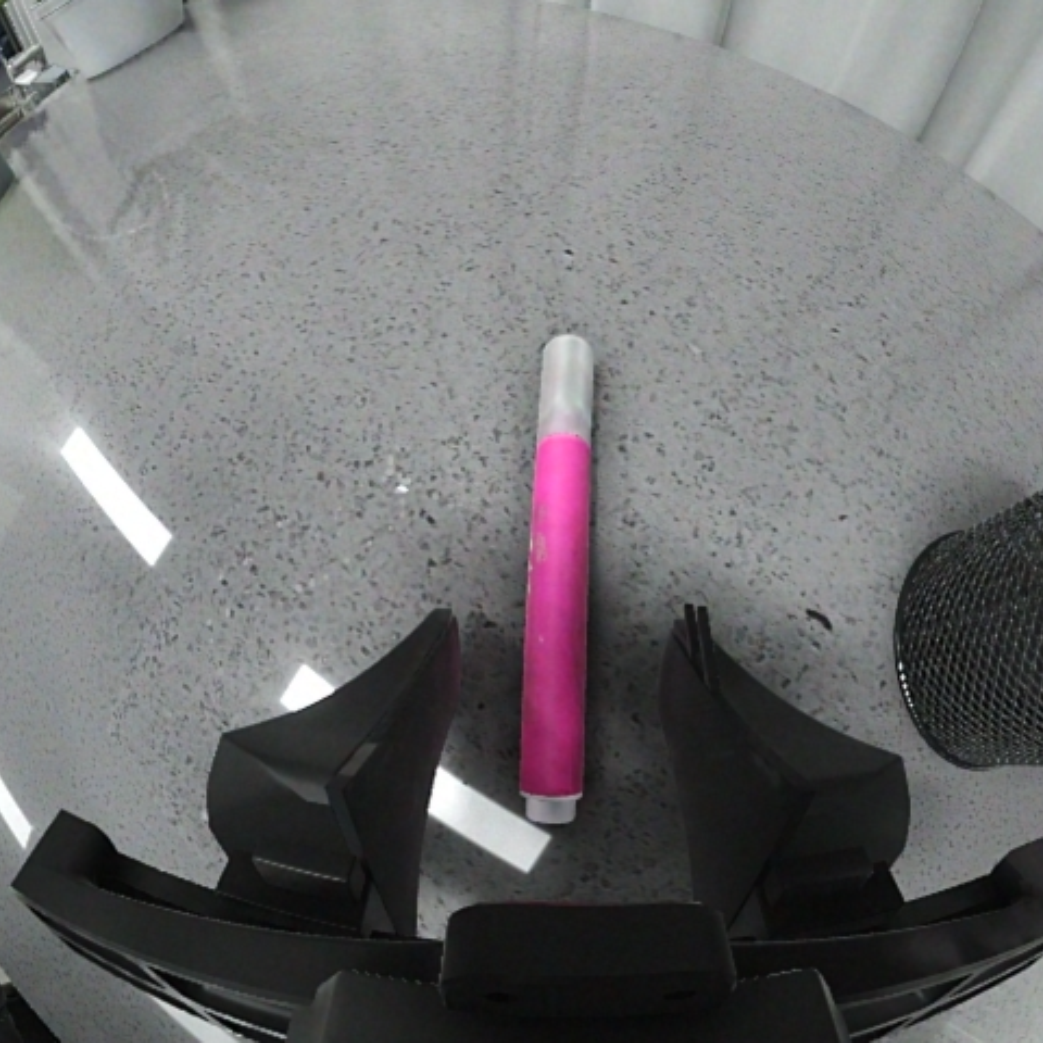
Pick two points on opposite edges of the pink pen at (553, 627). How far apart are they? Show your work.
Real size: about 1.5 cm
Endpoints: (526, 627), (586, 628)
Size in the image = sqrt((586 - 526)^2 + (628 - 627)^2) = 60 px
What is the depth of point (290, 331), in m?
0.165
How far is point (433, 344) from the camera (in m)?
0.167
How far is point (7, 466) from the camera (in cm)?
13.5
